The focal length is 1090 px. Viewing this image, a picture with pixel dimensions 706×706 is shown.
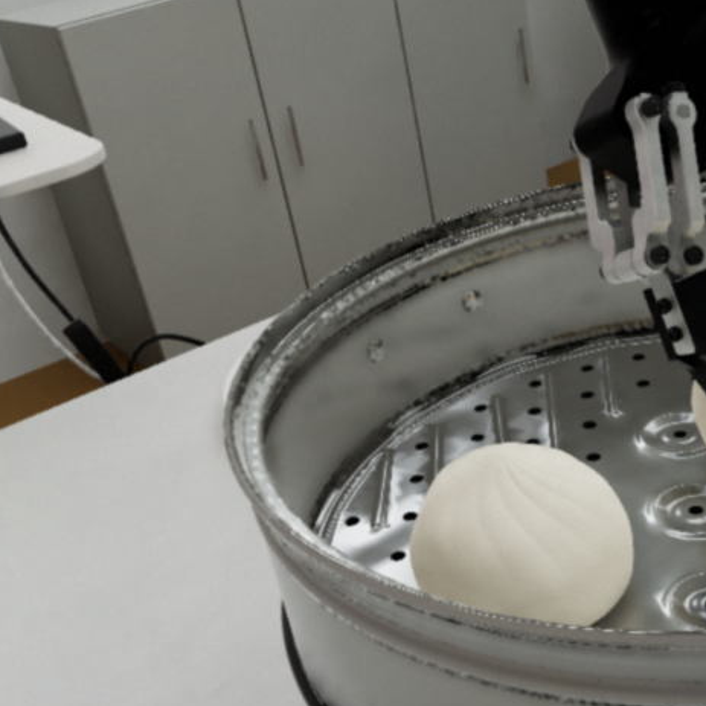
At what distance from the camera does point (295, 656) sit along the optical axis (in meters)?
0.353

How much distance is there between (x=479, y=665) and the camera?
247 millimetres

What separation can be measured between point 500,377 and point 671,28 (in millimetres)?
184

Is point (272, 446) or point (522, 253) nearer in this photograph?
point (272, 446)

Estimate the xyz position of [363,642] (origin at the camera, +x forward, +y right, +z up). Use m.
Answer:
(0.276, 0.003, -0.074)

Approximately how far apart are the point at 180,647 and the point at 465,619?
0.400m

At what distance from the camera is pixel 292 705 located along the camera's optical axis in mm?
545

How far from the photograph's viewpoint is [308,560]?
0.280 metres

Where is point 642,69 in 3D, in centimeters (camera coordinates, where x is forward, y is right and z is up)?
(34.6, 9.2, 9.0)

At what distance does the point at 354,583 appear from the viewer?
260mm

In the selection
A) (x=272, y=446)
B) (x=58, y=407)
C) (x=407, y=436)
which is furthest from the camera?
(x=58, y=407)

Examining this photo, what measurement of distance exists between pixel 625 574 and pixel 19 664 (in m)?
0.410

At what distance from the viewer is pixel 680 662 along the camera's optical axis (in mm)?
222

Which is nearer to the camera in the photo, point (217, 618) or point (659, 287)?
point (659, 287)

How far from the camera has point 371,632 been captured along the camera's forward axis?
0.881 feet

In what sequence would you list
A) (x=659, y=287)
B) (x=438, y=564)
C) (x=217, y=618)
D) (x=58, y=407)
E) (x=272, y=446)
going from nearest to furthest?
(x=438, y=564) → (x=659, y=287) → (x=272, y=446) → (x=217, y=618) → (x=58, y=407)

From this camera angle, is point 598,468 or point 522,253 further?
point 522,253

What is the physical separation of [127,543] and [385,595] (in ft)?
1.598

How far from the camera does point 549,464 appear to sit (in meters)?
0.334

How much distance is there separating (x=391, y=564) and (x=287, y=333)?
0.305 ft

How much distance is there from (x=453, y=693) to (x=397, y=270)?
0.720 ft

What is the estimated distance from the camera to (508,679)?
9.57 inches

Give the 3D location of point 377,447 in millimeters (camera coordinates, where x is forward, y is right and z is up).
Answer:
(453, 10, -39)
